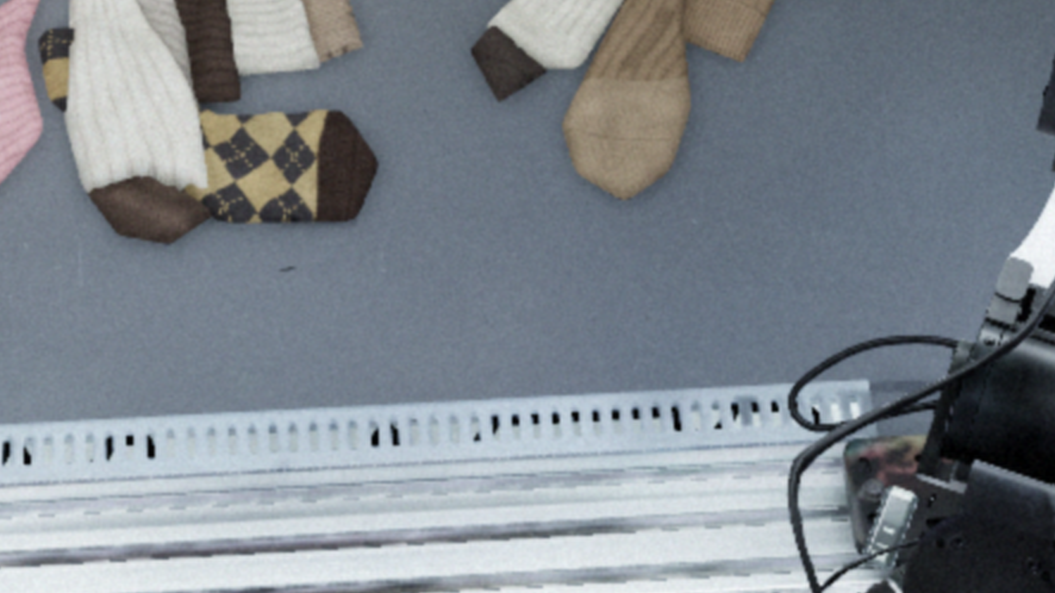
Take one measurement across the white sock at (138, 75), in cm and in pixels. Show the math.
Physical size ≈ 7.1 cm
Edge pixels: (69, 89), (190, 66)
Size in the image = √((190 - 69)² + (89 - 66)²) = 123 px
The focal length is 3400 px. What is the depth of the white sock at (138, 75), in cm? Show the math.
Depth = focal length · physical size / size in the image = 3400 · 7.1 / 123 = 196.3 cm
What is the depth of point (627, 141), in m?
1.946
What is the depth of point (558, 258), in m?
1.904
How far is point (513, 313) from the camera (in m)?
1.882
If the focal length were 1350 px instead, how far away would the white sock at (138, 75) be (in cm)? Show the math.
Depth = focal length · physical size / size in the image = 1350 · 7.1 / 123 = 77.9 cm
